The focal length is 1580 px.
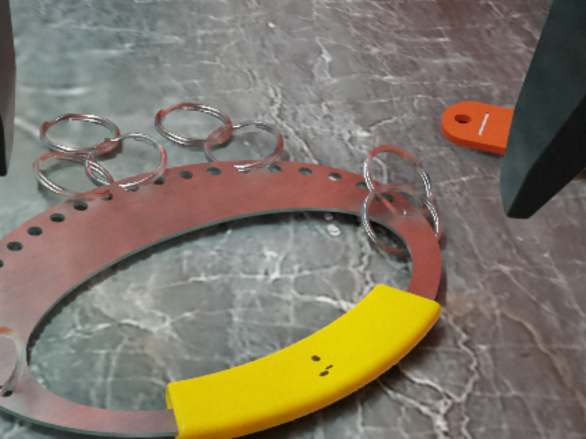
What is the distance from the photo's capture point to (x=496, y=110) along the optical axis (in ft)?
1.567

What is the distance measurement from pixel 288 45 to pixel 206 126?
0.059 meters

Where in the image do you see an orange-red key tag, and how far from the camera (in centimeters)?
(485, 118), 47.5 centimeters

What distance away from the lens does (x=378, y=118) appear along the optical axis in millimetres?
471

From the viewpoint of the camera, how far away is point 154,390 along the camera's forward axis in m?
0.359

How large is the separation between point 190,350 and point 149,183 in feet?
0.208

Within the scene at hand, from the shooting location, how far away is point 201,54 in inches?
19.10

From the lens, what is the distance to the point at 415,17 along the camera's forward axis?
52.8 cm

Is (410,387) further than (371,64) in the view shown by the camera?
No

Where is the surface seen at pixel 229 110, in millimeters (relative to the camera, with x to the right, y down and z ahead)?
(-19, -32, 461)

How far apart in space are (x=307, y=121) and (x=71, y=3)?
91 mm

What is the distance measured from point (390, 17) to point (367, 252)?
0.134 metres

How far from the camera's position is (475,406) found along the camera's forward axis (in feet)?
1.223

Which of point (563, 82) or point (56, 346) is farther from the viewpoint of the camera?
point (56, 346)

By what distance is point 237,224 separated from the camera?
16.37 inches

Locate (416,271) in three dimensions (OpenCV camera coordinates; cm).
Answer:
(3.2, 1.3, 40.3)

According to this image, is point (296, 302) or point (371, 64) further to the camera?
point (371, 64)

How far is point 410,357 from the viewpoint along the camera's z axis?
0.383 metres
